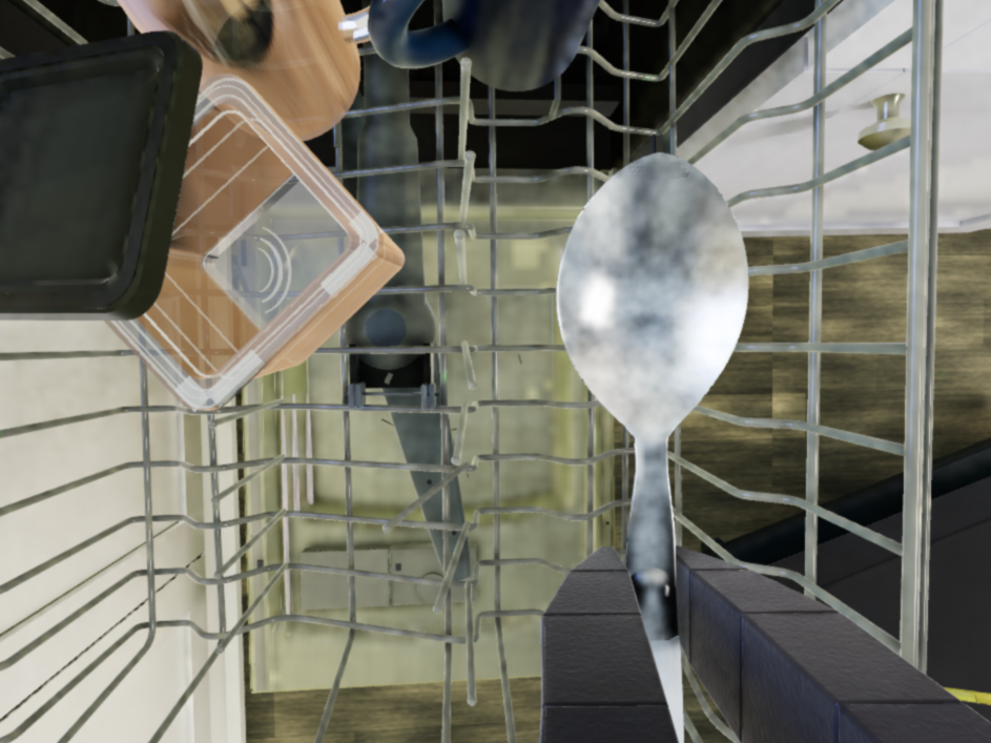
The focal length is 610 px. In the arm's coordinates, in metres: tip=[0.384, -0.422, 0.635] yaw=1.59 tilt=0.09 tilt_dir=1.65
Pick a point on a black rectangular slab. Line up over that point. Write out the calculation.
Black rectangular slab: pixel (39, 226)
Spot straight below the gripper: (497, 392)
Error right in the picture ≈ -0.186 m
Error up in the picture ≈ 0.102 m
Picture right, in the arm's axes = (cos(yaw), sin(yaw)) = (cos(1.59), sin(1.59)) = (-0.019, 1.000)
Picture up, in the arm's axes = (-sin(yaw), cos(yaw)) = (-1.000, -0.019)
Move = error right × picture right + error up × picture up = -0.186 × (-0.019, 1.000) + 0.102 × (-1.000, -0.019) = (-0.098, -0.188) m
Goal = tip + move = (0.384, -0.422) + (-0.098, -0.188) = (0.286, -0.610) m
Distance to move = √((-0.098)² + (-0.188)²) = 0.212 m
Lined up before moving (within 0.02 m)? 0.212 ≥ 0.02, so no
